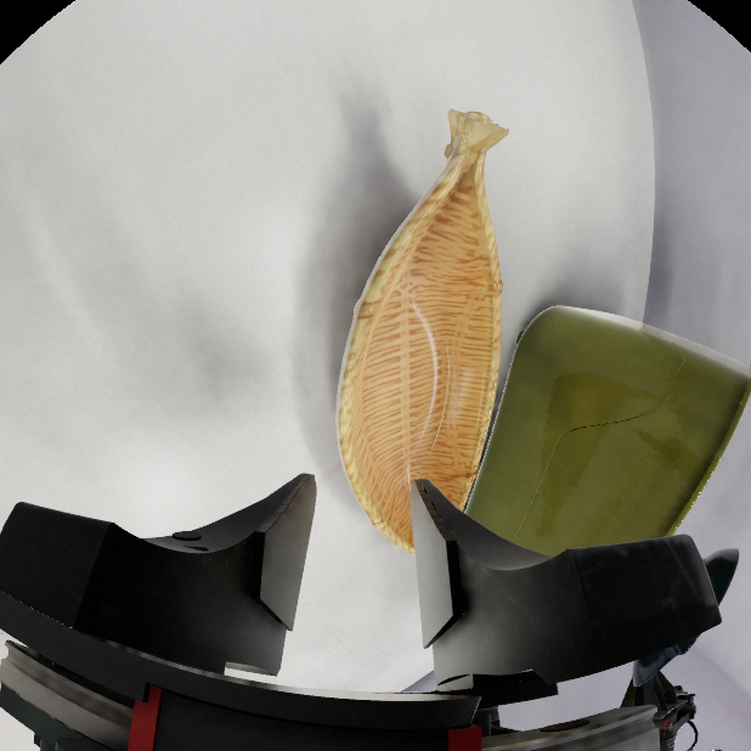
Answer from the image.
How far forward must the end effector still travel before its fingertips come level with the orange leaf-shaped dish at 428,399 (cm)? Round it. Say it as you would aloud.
Nine centimetres.
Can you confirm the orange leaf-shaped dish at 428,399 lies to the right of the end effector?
Yes.
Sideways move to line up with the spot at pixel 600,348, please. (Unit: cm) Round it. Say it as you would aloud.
Right: fifteen centimetres.
